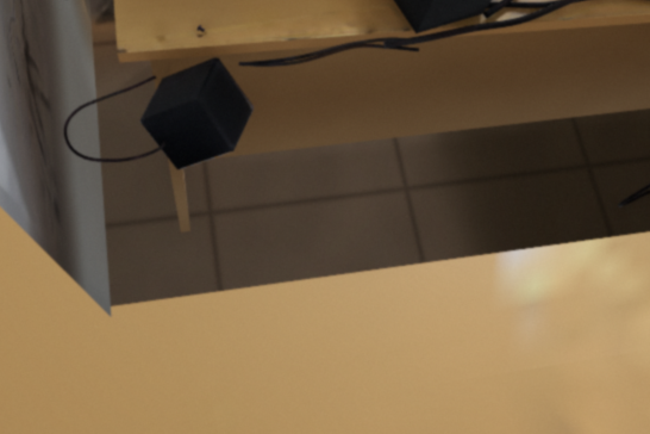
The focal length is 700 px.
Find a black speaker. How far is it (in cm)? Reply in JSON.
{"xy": [204, 100], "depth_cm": 60.0}
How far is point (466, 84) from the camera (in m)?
0.90
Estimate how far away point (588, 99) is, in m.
1.03
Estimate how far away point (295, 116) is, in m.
0.92
